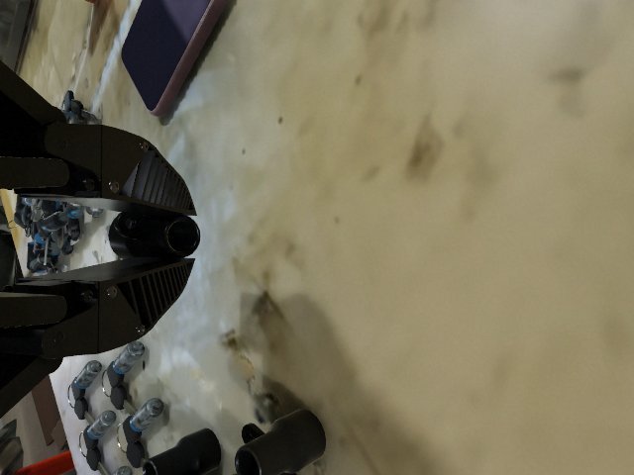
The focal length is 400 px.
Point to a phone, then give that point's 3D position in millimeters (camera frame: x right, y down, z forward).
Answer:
(155, 64), at (-119, -127, 296)

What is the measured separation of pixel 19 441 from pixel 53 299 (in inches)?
51.60

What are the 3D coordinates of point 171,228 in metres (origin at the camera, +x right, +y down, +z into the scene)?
(-0.068, -0.004, 0.190)

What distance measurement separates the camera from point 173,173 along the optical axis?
161 mm

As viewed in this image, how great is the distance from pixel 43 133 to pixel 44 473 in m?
1.300

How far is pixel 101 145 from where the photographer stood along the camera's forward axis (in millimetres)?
120

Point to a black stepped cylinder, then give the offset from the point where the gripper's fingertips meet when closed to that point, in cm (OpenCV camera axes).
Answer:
(285, 436), offset (5.3, 9.7, 1.2)

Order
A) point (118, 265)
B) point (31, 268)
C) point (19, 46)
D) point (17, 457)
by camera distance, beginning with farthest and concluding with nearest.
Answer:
point (17, 457)
point (19, 46)
point (31, 268)
point (118, 265)

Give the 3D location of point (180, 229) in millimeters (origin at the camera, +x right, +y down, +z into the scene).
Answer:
(-63, -4, 186)

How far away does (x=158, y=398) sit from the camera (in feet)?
0.992

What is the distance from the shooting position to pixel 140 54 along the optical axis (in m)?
0.309

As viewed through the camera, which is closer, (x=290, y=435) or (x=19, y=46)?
(x=290, y=435)

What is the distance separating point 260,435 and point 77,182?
0.145m

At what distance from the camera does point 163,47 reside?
28.8 cm

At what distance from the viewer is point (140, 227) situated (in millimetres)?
174

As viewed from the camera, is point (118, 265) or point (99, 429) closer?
point (118, 265)

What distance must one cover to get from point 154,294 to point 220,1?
0.200m

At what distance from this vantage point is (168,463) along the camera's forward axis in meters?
0.239

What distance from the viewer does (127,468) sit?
12.92 inches
